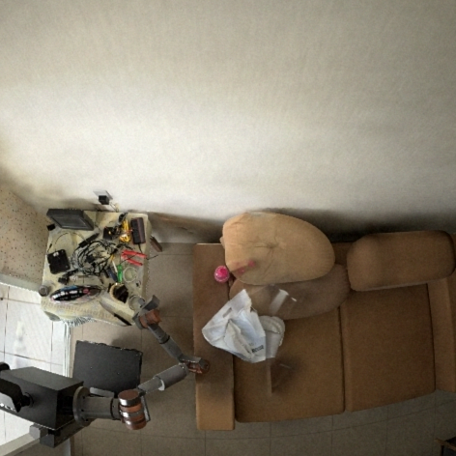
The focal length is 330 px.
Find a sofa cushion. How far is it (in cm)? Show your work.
Position in the image: (289, 242)
Endpoints: (225, 250), (330, 241)
Size in the image = sqrt((330 - 225)^2 + (250 - 241)^2) = 105 px
Physical size ≈ 61.3 cm
Depth = focal length * physical size / size in the image = 330 * 61.3 / 105 = 192.7 cm
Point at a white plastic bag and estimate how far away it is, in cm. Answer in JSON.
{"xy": [231, 333], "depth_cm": 172.5}
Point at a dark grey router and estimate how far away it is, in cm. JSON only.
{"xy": [86, 223], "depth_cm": 177.5}
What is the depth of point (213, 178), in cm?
150.3
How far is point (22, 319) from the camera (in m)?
2.412
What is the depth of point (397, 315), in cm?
196.9
